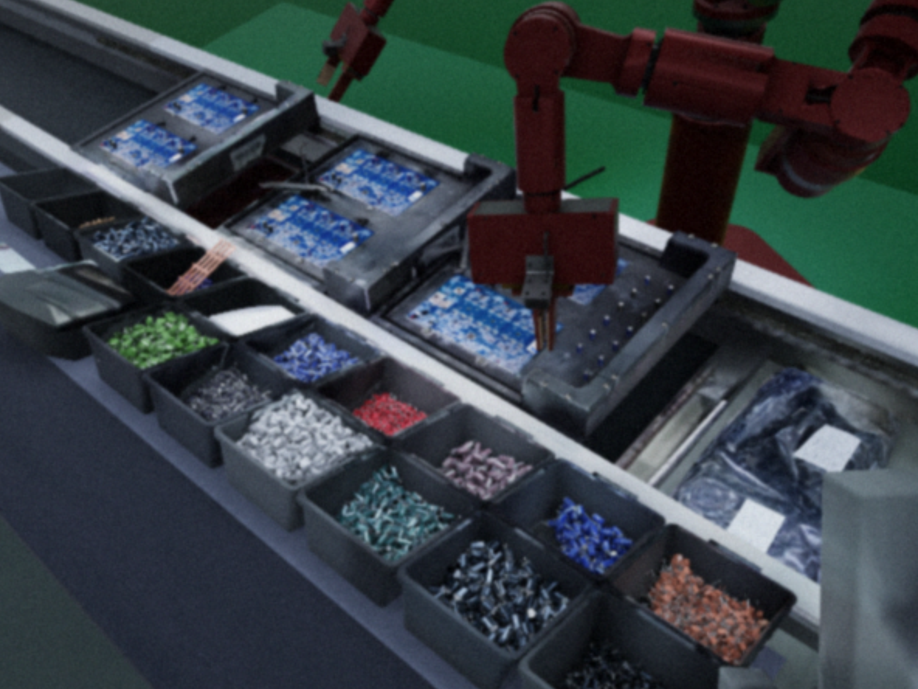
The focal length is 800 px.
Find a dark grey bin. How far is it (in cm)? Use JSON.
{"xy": [368, 565], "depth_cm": 66.9}
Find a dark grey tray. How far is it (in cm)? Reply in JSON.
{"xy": [261, 128], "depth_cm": 123.2}
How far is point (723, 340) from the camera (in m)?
1.030
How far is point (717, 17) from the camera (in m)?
1.196
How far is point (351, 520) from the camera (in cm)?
74.3
